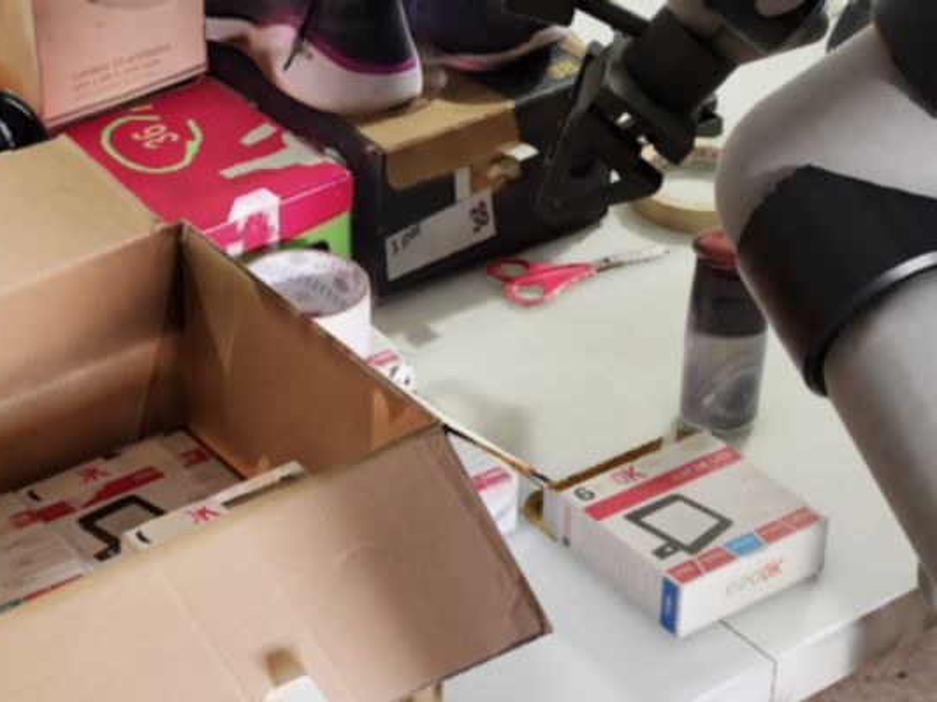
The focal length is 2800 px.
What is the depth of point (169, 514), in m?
1.391
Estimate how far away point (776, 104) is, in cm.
105.1
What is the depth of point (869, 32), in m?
1.031
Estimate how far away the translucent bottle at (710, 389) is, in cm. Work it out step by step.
Real size ≈ 4.7 cm
Edge pixels: (680, 388), (760, 392)
Apparent size = √((760 - 680)² + (392 - 388)²) = 80 px
Distance = focal length · real size / apparent size = 2800 · 4.7 / 80 = 164.5 cm
